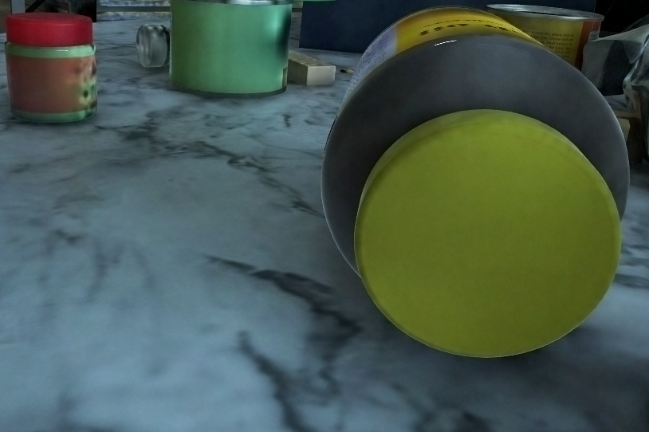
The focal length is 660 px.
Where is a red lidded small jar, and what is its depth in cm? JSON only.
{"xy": [68, 76], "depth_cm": 34.5}
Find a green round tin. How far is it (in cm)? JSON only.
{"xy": [213, 49], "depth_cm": 42.5}
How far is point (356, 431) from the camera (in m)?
0.144
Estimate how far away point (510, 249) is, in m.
0.139
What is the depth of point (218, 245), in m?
0.226
